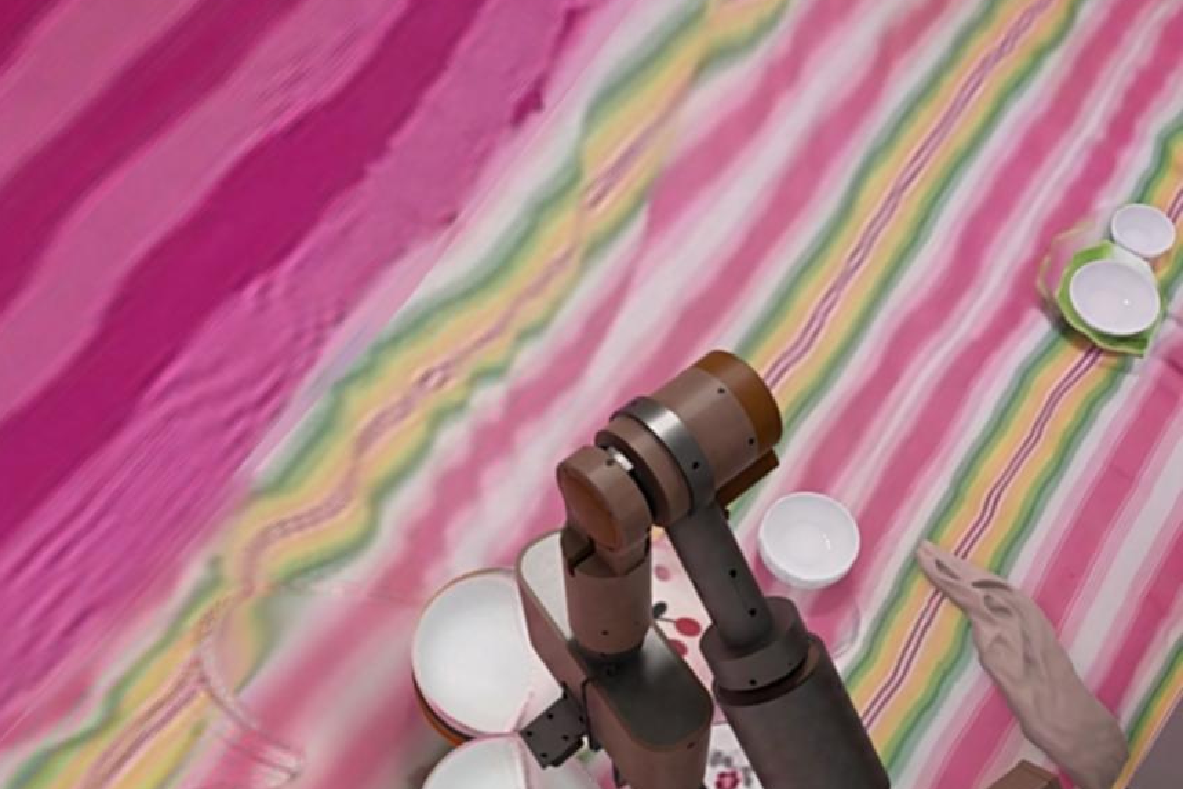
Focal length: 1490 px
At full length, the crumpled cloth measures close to 215 millimetres.
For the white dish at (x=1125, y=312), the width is 77 millimetres.
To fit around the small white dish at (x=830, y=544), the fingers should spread 78 millimetres.
